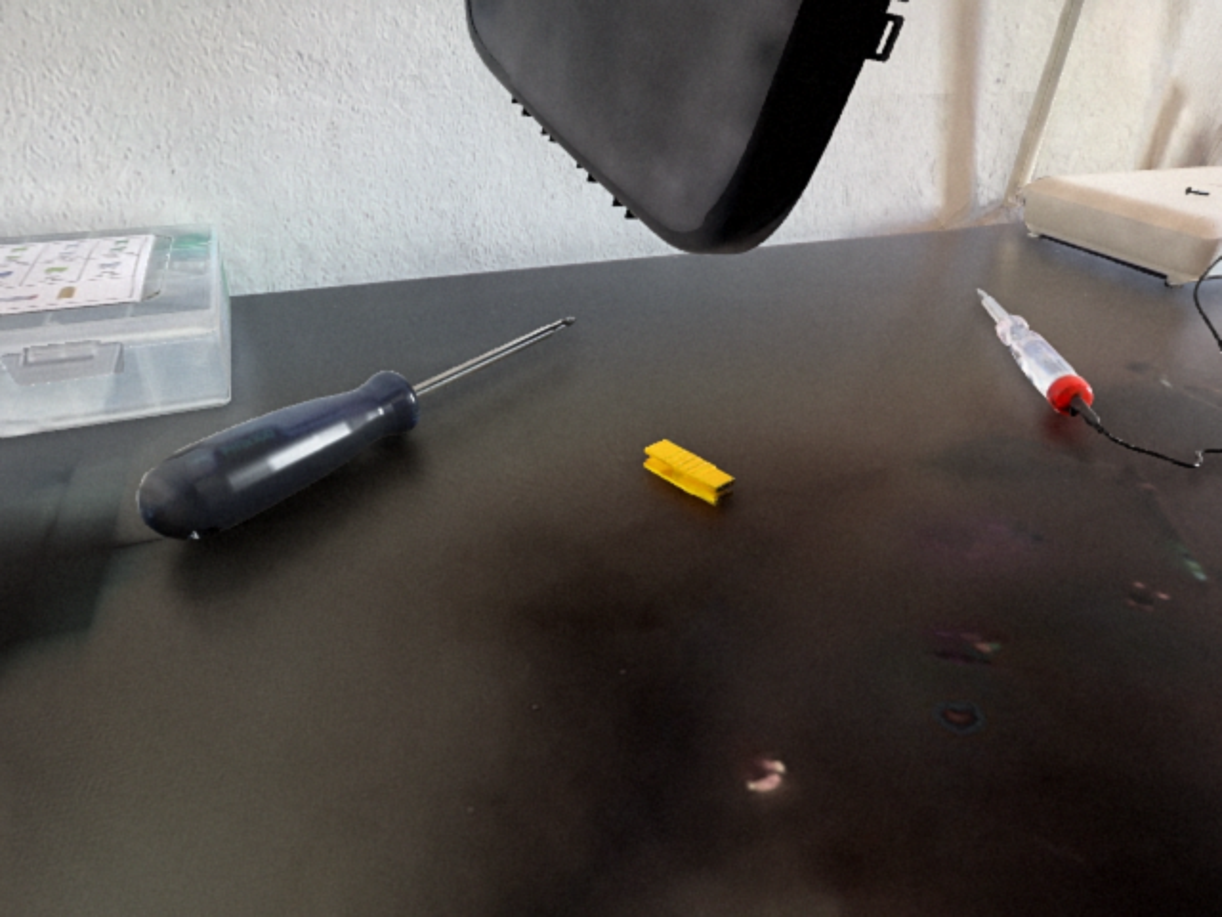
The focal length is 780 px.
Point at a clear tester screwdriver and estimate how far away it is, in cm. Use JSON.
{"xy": [1056, 381], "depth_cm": 29.3}
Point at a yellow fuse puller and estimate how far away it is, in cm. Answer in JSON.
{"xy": [688, 467], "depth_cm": 24.3}
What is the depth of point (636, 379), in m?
0.312
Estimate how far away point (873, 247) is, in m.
0.482
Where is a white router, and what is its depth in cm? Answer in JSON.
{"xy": [1146, 230], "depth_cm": 43.2}
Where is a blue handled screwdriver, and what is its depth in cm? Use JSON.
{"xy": [256, 467], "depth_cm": 21.5}
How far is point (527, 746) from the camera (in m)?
0.160
